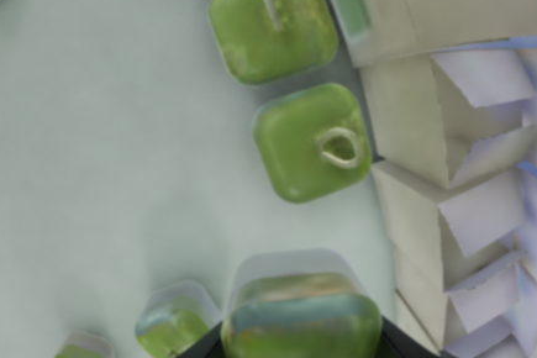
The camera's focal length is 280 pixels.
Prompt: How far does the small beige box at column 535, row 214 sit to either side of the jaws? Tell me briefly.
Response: From here, 4.0 inches right.

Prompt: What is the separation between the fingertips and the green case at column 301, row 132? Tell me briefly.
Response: approx 2.8 inches

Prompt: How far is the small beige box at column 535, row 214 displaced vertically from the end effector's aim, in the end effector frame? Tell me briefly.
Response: 1.6 inches up relative to the gripper axis.

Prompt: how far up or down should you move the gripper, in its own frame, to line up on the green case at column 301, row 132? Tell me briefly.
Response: Go 2.5 inches up.

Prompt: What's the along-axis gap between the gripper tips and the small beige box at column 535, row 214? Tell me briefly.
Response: I'd say 0.5 inches.

